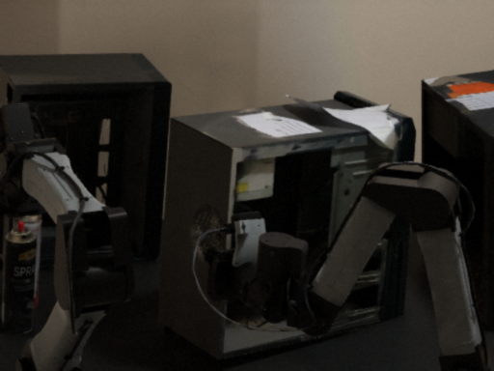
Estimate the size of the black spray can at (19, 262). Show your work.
Physical size ≈ 19.1 cm
Endpoints: (16, 334), (21, 221)
Size in pixels = √((21 - 16)² + (334 - 221)²) = 113 px
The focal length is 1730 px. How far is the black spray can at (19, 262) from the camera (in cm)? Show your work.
Depth = focal length × physical size / size in pixels = 1730 × 19.1 / 113 = 292.4 cm
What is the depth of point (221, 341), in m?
2.73
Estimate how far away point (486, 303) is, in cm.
290.8
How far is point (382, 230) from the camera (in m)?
2.48
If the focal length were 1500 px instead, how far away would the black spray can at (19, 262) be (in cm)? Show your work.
Depth = focal length × physical size / size in pixels = 1500 × 19.1 / 113 = 253.5 cm
